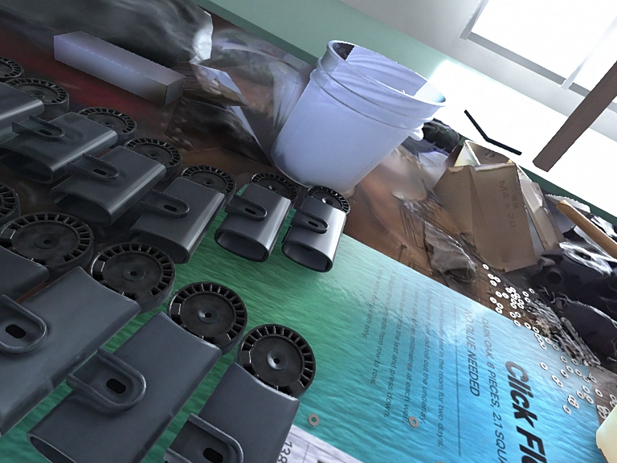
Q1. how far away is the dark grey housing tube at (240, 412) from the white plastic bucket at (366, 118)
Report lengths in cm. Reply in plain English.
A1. The white plastic bucket at (366, 118) and the dark grey housing tube at (240, 412) are 35.0 cm apart.

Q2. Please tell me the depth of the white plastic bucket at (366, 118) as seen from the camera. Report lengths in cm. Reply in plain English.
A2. Relative to the camera, the white plastic bucket at (366, 118) sits at a depth of 45.5 cm.

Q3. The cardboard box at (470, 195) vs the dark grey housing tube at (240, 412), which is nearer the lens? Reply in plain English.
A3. The nearer to the camera, of the cardboard box at (470, 195) and the dark grey housing tube at (240, 412), is the dark grey housing tube.

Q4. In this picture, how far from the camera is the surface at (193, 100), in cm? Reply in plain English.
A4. The range from the camera to the surface at (193, 100) is 62.2 cm.

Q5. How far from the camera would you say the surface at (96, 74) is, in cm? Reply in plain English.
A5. Measured from the camera, the surface at (96, 74) is 56.3 cm away.

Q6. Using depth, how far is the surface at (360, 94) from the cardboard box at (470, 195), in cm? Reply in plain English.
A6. distance from the surface at (360, 94) to the cardboard box at (470, 195) is roughly 28.8 cm

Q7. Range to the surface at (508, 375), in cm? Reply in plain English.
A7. From the lens, the surface at (508, 375) is about 41.2 cm away.

